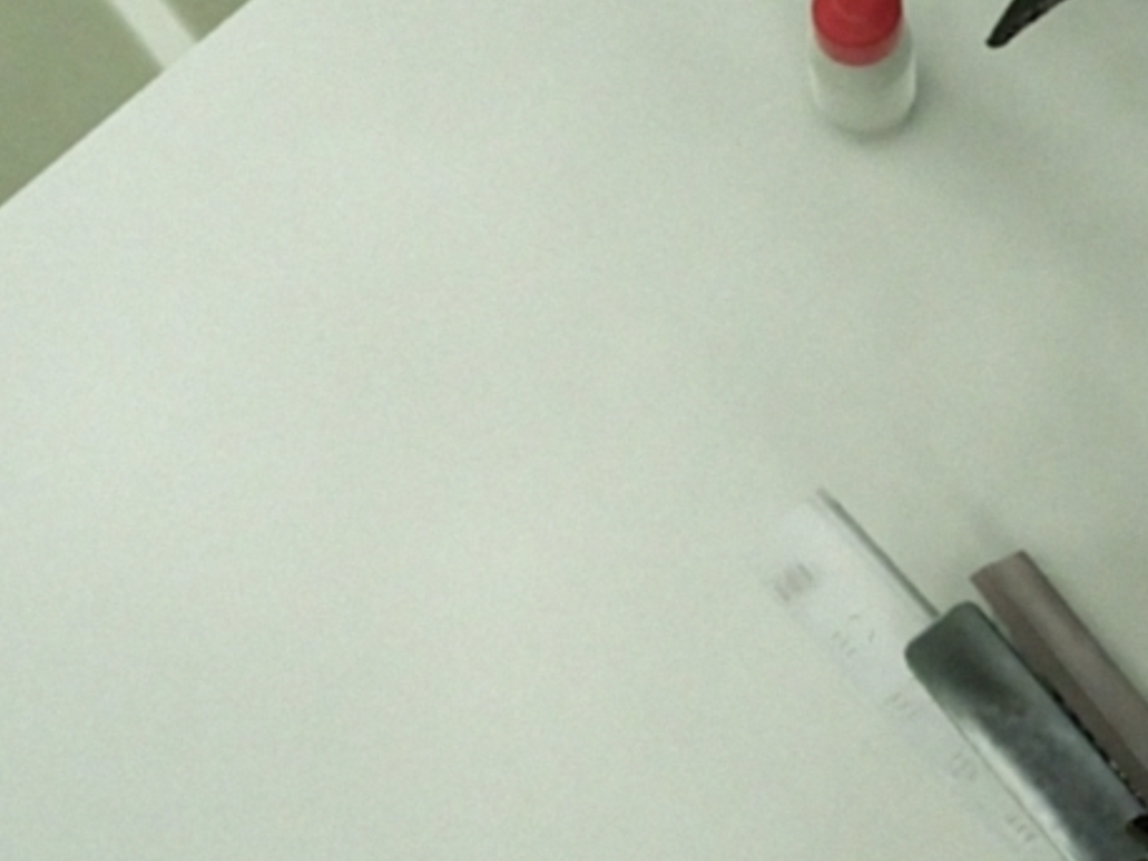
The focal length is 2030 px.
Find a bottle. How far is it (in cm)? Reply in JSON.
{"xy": [852, 91], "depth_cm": 114.0}
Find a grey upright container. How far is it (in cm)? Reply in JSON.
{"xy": [1036, 726], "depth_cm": 101.2}
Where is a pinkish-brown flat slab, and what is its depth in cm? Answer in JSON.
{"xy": [1073, 658], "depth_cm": 104.4}
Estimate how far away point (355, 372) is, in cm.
126.7
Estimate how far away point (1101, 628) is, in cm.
113.8
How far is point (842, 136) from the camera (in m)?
1.230
